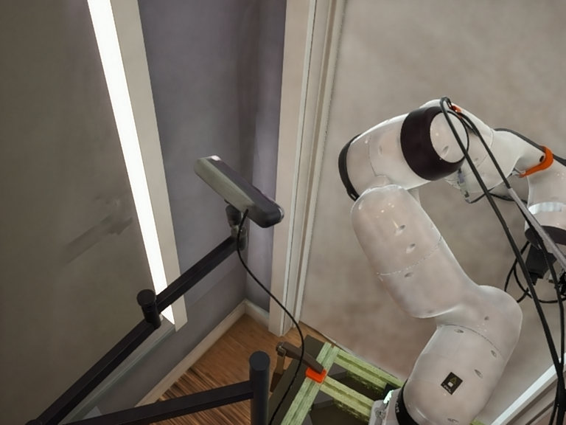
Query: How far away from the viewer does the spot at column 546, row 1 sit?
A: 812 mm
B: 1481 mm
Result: A
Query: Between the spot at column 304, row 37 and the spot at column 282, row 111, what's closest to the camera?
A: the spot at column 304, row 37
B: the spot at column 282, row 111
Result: A
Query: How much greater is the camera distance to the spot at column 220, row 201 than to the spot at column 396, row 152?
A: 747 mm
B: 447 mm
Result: A
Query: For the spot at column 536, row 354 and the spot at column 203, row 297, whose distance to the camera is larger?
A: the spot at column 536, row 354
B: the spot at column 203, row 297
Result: B
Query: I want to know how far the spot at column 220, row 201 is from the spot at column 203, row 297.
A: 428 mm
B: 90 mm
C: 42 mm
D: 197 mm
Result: A
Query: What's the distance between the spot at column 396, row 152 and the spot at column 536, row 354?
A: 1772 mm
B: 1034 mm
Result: B
